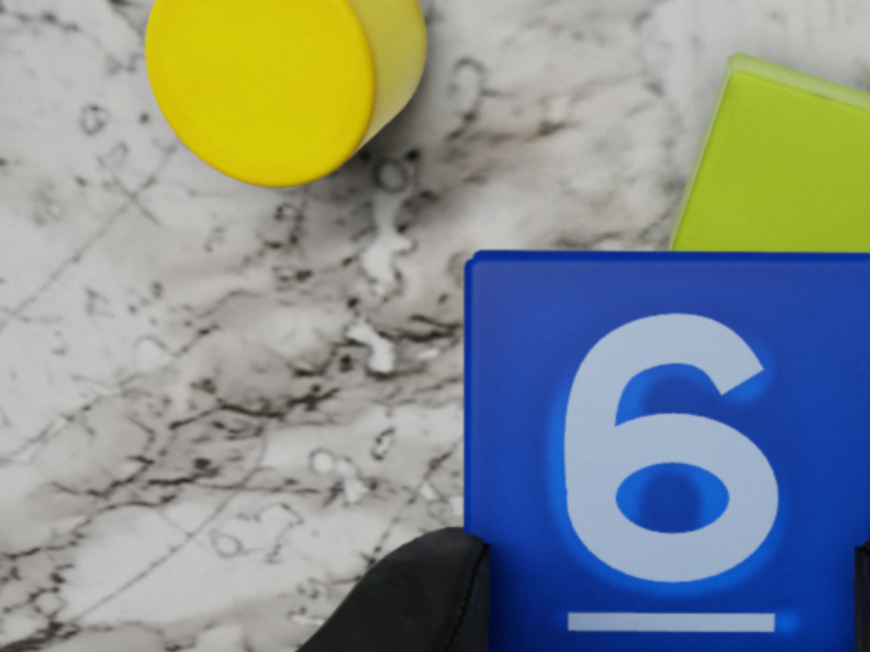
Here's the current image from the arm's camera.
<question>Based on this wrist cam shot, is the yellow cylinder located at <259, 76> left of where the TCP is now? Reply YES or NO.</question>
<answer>YES</answer>
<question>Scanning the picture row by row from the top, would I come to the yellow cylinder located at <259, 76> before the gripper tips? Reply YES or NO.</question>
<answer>YES</answer>
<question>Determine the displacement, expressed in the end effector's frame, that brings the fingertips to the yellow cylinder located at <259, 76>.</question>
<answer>left: 0.048m / up: 0.025m / forward: 0.074m</answer>
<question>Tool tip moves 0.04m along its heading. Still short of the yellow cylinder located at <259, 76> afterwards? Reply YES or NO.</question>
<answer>YES</answer>
